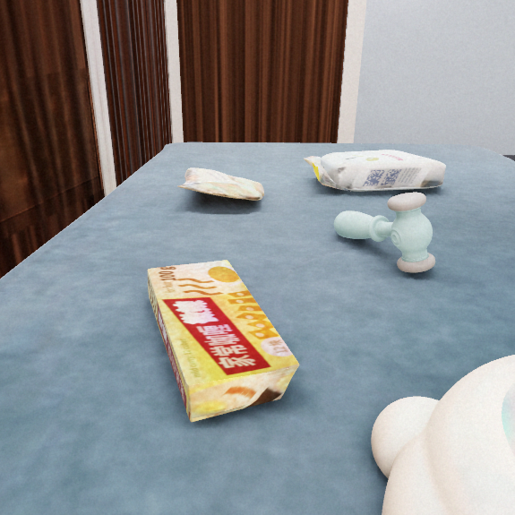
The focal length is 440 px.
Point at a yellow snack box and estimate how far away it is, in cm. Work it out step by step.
Position in the image: (198, 341)
Edge pixels: (166, 349), (266, 316)
Size in pixels = sqrt((266 - 166)**2 + (349 - 316)**2) = 105 px
Physical size ~ 7.1 cm
Distance = focal length * physical size / size in pixels = 440 * 7.1 / 105 = 29.8 cm
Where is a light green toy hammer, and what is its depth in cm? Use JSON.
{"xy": [403, 236], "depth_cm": 39.8}
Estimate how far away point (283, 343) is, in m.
0.274
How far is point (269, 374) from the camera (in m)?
0.253
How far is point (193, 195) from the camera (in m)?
0.655
